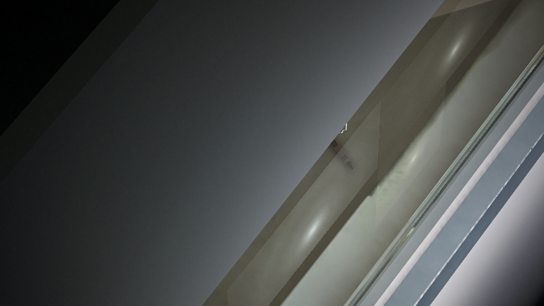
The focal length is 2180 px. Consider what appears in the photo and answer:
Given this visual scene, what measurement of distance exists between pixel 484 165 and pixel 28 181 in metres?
1.60

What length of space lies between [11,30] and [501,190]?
5.518 ft

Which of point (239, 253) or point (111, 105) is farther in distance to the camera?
point (239, 253)

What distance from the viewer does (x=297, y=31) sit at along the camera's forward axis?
5.760 ft

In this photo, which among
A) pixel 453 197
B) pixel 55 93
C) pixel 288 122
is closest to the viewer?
pixel 55 93

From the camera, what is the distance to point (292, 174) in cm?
197.6

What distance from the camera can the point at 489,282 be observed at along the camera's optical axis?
3.22 meters

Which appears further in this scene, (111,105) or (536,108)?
(536,108)

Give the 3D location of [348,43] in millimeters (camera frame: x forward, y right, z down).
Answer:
(1900, 66, -96)

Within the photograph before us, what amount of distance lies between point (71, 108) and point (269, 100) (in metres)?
0.39

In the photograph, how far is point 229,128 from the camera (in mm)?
1740

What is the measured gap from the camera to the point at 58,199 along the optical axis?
149.7cm

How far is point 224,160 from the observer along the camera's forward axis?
177.5cm

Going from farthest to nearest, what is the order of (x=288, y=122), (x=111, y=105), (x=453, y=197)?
(x=453, y=197) → (x=288, y=122) → (x=111, y=105)

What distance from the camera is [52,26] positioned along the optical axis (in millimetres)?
1388

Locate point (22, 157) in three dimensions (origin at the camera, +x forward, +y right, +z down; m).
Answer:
(1.400, -0.161, 0.003)

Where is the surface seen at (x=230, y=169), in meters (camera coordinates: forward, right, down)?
(1.804, -0.034, 0.014)

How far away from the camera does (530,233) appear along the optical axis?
330.2 cm

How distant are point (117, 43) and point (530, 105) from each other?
1650 mm

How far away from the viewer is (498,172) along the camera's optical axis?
117.99 inches

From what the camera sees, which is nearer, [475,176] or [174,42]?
[174,42]

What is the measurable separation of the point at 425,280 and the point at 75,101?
5.061ft

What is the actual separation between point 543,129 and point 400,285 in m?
0.32
